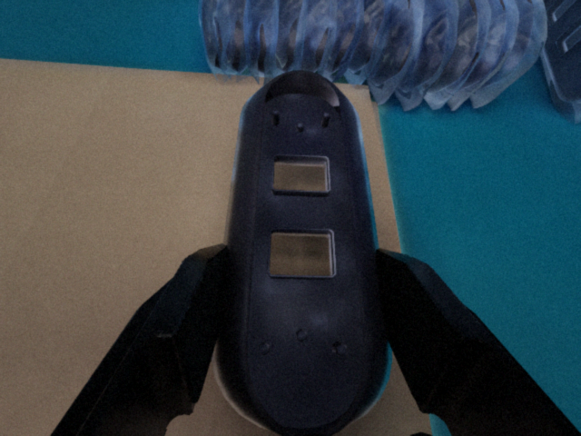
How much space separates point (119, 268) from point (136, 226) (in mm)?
24

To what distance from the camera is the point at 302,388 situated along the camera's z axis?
0.268 ft

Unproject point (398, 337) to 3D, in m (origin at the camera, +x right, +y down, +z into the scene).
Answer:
(0.033, 0.036, 0.073)

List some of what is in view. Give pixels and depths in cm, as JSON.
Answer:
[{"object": "bagged housing", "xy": [321, 22], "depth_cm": 15.8}, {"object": "dark oval shell", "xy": [296, 328], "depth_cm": 8.9}]

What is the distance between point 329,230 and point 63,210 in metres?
0.151

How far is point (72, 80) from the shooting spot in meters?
0.183

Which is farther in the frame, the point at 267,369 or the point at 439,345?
the point at 267,369

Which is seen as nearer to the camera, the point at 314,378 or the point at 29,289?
the point at 314,378

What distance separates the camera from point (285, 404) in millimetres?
80

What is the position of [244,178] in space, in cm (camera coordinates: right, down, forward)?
(-1.9, -1.6, 10.0)

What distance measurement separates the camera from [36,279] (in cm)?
12.3

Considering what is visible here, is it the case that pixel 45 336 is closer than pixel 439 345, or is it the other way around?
pixel 439 345

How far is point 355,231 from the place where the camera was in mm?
90

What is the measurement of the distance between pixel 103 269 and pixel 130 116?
0.108 metres

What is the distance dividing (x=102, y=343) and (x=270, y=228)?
0.313ft

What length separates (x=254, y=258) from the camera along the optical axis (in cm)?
9.9

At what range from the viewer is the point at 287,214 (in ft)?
0.354

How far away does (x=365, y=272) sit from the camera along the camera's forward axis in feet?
0.277
